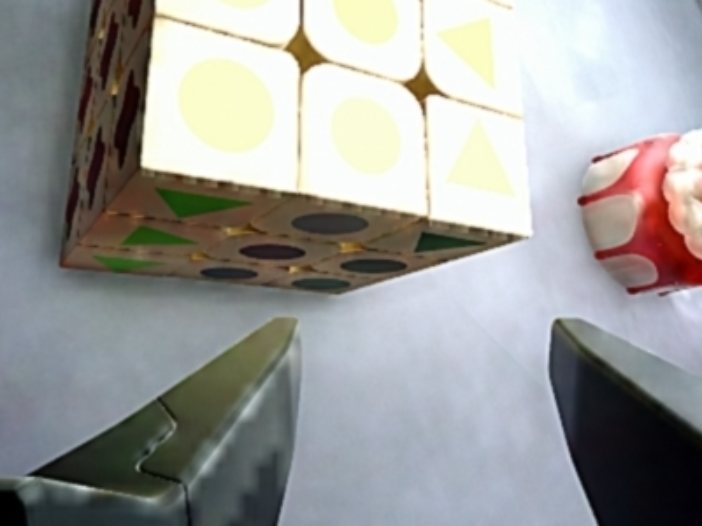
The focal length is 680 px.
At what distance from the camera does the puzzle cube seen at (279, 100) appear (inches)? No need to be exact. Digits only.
5

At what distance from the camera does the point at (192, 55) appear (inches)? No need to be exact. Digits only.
5

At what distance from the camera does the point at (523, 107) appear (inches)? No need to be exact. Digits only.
11

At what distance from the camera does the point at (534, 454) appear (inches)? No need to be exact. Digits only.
10

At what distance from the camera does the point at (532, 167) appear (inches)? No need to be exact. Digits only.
11

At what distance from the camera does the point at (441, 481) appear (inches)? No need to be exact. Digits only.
9

